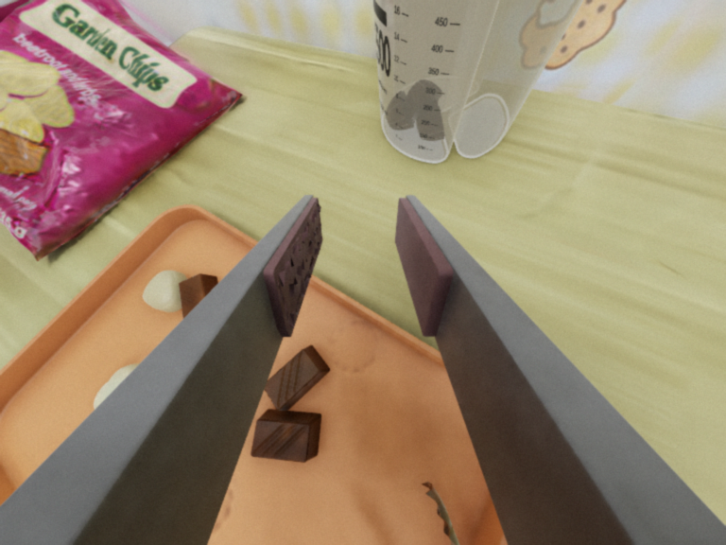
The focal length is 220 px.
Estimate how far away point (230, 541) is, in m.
0.122
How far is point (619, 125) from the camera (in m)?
0.195
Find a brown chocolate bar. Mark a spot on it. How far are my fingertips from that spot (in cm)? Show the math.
Where the fingertips would meet: pixel (359, 219), depth ≈ 9.3 cm
Brown chocolate bar: pixel (299, 446), depth ≈ 12.1 cm
Forward = object depth - fingertip depth = 12.1 - 9.3 = 2.8 cm
Right of the fingertips ≈ -3.4 cm
Down from the fingertips ≈ 11.7 cm
Total distance = sqrt(forward^2 + right^2 + down^2) = sqrt(2.8^2 + (-3.4)^2 + 11.7^2) = 12.5 cm
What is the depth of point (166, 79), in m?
0.230
